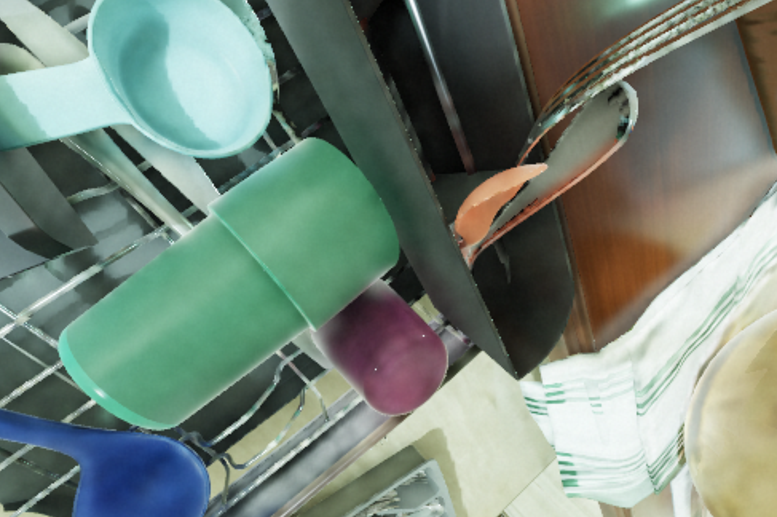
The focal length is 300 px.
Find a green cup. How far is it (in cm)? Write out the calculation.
Location: (211, 329)
Edge pixels: (83, 390), (374, 190)
Size in pixels = sqrt((374 - 83)^2 + (390 - 190)^2) = 353 px
True size: about 13.9 cm
Depth = focal length * true size / size in pixels = 300 * 13.9 / 353 = 11.8 cm
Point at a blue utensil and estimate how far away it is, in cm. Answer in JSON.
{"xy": [163, 508], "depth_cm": 21.3}
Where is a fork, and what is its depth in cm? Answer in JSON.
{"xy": [576, 91], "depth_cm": 9.2}
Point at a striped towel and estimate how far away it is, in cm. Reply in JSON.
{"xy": [653, 382], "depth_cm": 23.5}
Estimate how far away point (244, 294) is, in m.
0.127
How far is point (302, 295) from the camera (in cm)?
13.5
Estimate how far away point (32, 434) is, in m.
0.161
